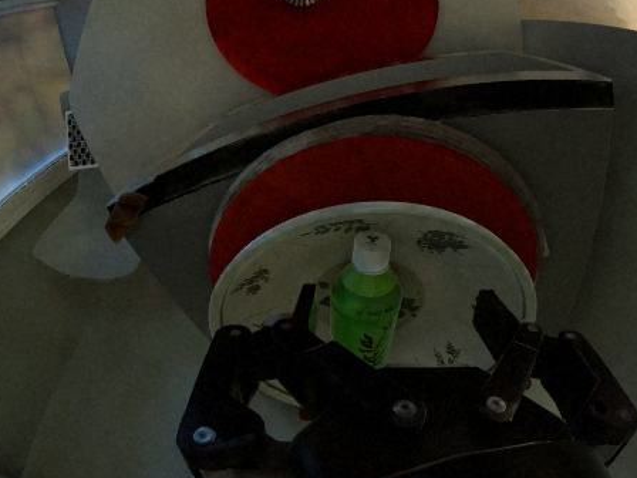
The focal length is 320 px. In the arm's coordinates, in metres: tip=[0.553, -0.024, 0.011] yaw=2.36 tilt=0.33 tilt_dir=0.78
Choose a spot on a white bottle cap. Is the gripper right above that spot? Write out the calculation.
White bottle cap: pixel (374, 255)
Spot straight below the gripper: (385, 215)
Offset right in the picture ≈ -0.006 m
Offset up in the picture ≈ -0.028 m
Picture right, in the arm's axes = (cos(yaw), sin(yaw)) = (cos(2.36), sin(2.36)) = (-0.710, 0.704)
Picture up, in the arm's axes = (-sin(yaw), cos(yaw)) = (-0.704, -0.710)
Move = offset right · picture right + offset up · picture up = -0.006 · (-0.710, 0.704) + (-0.028) · (-0.704, -0.710) = (0.024, 0.016) m
New position = tip + move = (0.553, -0.024) + (0.024, 0.016) = (0.577, -0.008) m
Distance to move = √(0.024² + 0.016²) = 0.029 m
Lined up (within 0.02 m)? 0.029 ≥ 0.02, so no
